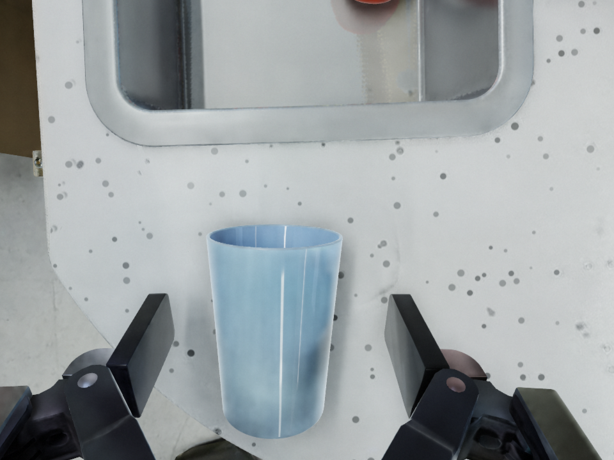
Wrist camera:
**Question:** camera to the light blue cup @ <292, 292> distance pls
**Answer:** About 0.12 metres.

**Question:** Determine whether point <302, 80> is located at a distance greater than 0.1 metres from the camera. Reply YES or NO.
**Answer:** YES.

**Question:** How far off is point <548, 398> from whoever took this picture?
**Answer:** About 0.10 metres.

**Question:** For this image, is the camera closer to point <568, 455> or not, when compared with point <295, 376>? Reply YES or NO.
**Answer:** YES.

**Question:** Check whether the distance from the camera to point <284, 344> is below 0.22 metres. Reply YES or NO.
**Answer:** YES.

